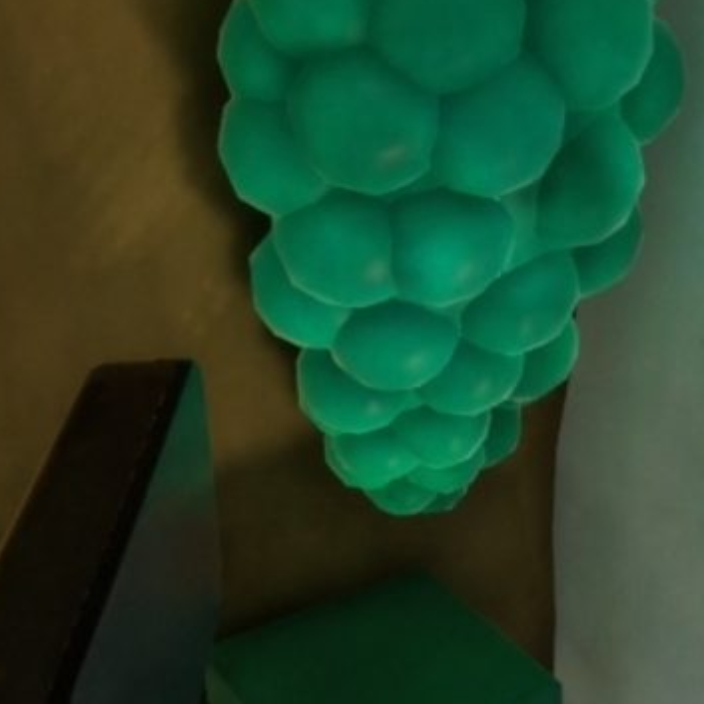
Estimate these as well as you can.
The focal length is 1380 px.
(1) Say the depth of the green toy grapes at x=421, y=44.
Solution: 10.3 cm
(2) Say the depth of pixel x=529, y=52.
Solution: 10.8 cm
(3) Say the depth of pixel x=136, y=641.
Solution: 7.8 cm
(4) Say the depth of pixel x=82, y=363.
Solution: 13.2 cm
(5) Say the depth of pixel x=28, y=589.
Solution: 7.2 cm
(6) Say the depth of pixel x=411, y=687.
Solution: 14.7 cm
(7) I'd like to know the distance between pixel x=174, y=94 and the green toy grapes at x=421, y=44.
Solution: 3.2 cm
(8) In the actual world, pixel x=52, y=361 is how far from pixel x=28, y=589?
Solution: 6.0 cm
